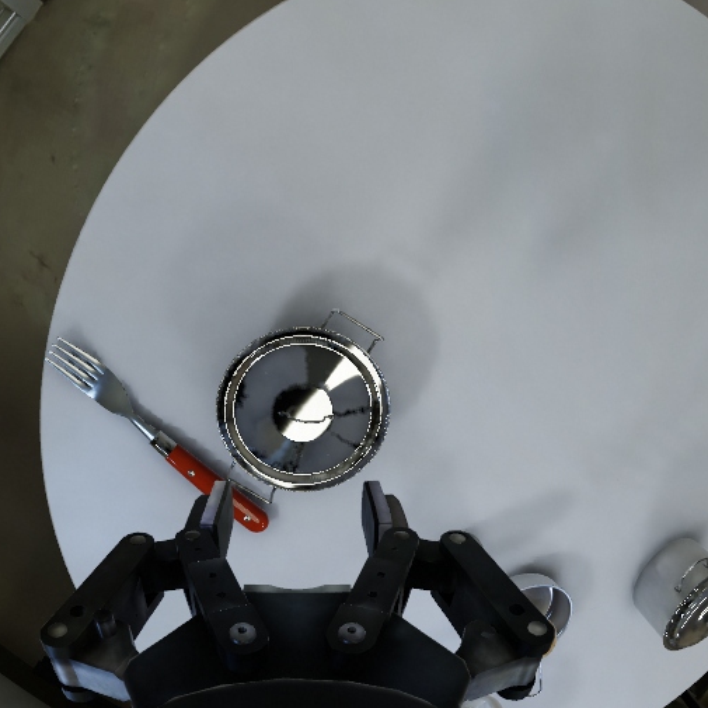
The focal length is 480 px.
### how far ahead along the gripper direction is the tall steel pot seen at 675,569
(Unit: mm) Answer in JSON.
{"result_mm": 78}

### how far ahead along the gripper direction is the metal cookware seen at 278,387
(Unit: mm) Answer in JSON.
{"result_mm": 79}

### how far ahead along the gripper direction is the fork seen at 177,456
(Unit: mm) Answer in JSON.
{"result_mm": 105}

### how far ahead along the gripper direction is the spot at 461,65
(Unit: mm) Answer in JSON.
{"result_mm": 123}

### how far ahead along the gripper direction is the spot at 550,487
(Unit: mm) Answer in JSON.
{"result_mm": 116}

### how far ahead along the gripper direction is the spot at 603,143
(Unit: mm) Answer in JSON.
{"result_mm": 122}

